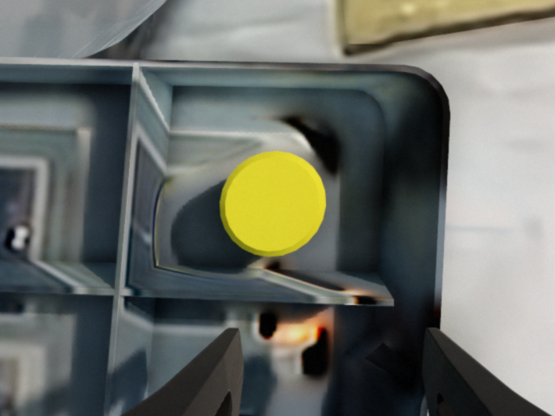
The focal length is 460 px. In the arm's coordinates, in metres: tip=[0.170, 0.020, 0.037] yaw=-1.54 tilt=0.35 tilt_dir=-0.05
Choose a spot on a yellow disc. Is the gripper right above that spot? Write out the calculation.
Yellow disc: pixel (285, 212)
Going straight down, the gripper lands at: (325, 289)
Gap right in the image ≈ -0.012 m
Gap up in the image ≈ 0.031 m
Image right, in the arm's axes = (cos(yaw), sin(yaw)) = (cos(-1.54), sin(-1.54)) = (0.031, -1.000)
Image up, in the arm's axes = (-sin(yaw), cos(yaw)) = (1.000, 0.031)
Move = gap right * image right + gap up * image up = -0.012 * (0.031, -1.000) + 0.031 * (1.000, 0.031) = (0.031, 0.013) m
Goal = tip + move = (0.170, 0.020) + (0.031, 0.013) = (0.201, 0.033) m
Distance to move = sqrt(0.031^2 + 0.013^2) = 0.034 m
Lined up (within 0.02 m)? 0.034 >= 0.02, so no
